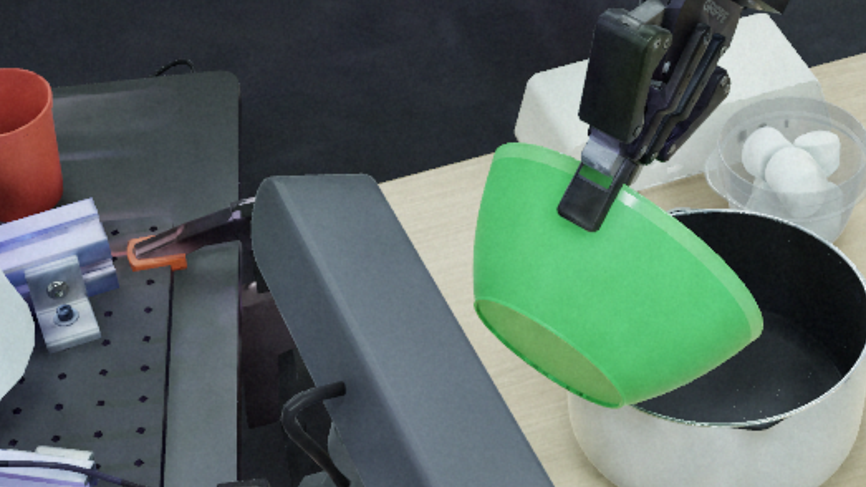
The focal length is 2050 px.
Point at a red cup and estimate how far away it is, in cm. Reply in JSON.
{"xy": [9, 183], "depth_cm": 135.0}
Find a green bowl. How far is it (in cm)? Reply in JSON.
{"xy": [661, 335], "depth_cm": 94.7}
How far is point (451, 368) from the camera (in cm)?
52.9
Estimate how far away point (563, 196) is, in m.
0.941
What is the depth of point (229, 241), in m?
1.315
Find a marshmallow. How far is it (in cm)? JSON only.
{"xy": [762, 153], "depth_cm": 122.3}
